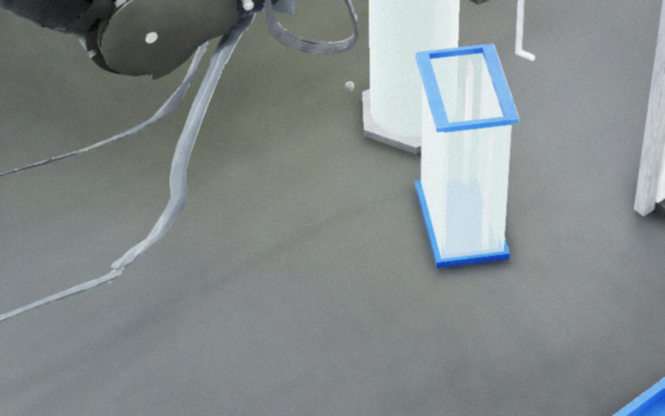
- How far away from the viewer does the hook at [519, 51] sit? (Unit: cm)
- ~90.7 centimetres
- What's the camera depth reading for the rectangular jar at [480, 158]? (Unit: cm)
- ~87.2 centimetres
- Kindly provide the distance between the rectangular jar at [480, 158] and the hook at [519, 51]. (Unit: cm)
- ~7.4 centimetres
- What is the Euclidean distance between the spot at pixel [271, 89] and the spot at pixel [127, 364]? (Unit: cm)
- ~23.7 centimetres
